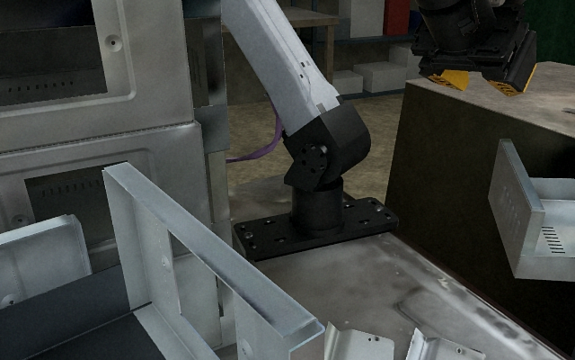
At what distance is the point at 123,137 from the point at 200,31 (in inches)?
4.67

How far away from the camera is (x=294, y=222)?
0.570 m

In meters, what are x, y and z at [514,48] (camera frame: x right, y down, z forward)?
(0.207, -0.120, 0.429)

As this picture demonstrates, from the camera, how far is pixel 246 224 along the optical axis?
1.907 feet

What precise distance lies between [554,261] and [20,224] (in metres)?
0.501

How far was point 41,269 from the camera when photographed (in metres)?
0.267

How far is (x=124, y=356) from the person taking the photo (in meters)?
0.244

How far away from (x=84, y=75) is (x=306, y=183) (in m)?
0.244

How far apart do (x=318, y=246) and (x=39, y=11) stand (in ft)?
1.274

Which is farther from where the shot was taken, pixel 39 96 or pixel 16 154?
pixel 39 96

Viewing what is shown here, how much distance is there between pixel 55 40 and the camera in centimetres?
42.5

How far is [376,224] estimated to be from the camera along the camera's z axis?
0.576m

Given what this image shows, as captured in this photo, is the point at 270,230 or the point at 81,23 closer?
the point at 81,23

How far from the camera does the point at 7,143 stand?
0.818 ft

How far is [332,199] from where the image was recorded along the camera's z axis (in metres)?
0.540

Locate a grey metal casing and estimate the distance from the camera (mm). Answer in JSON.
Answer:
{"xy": [516, 200], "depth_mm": 523}

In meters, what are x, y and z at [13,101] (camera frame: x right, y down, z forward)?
(-0.200, -0.057, 0.343)

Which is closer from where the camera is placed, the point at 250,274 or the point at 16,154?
the point at 250,274
